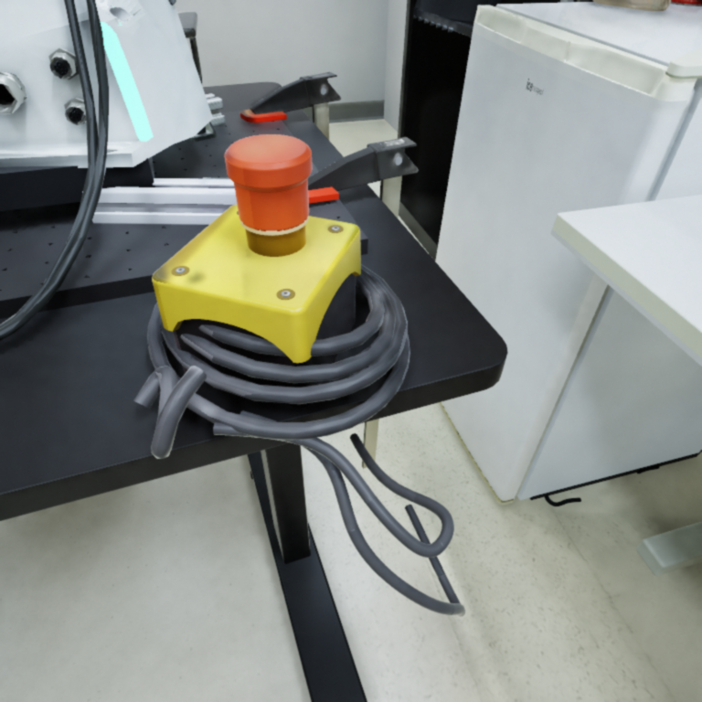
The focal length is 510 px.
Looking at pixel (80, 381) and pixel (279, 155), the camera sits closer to pixel (279, 155).
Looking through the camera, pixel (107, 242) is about 35.7 cm away.
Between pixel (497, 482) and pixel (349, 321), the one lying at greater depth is pixel (497, 482).
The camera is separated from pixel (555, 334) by 80.7 cm.
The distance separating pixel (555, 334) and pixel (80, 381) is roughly 71.1 cm.
